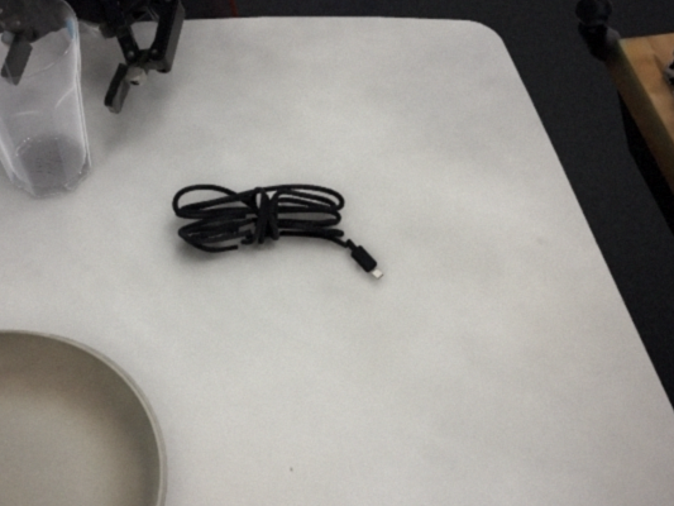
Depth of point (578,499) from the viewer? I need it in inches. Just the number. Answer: 23.5
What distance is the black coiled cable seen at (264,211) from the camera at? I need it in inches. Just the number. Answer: 26.0
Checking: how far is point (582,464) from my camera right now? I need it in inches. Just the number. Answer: 24.1
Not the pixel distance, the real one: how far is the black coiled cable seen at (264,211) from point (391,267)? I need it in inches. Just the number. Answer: 4.4
